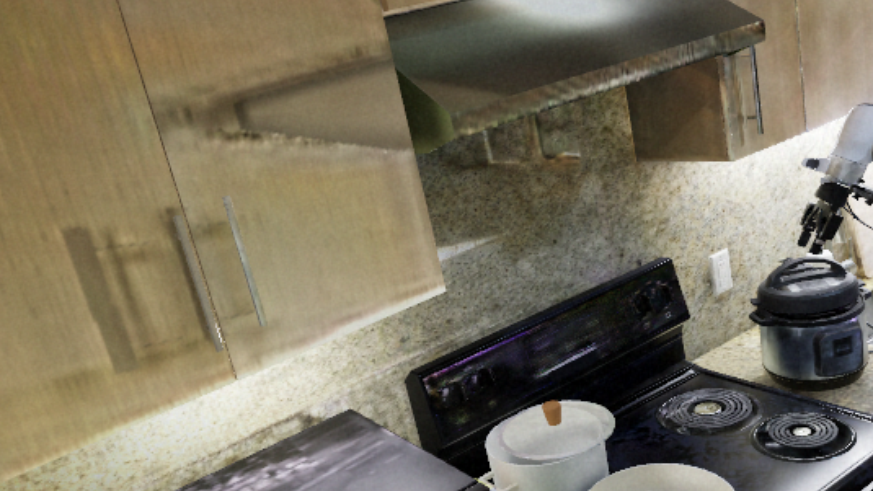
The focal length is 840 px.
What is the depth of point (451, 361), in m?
1.75
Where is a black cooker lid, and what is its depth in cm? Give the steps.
Location: (813, 296)
Opposite edges: (759, 285), (864, 285)
Size in the image = 864 - 759 = 105 px
Actual size ≈ 23.6 cm
Depth = focal length · actual size / size in the image = 840 · 23.6 / 105 = 188.8 cm
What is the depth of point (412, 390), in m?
1.76
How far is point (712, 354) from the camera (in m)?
2.30
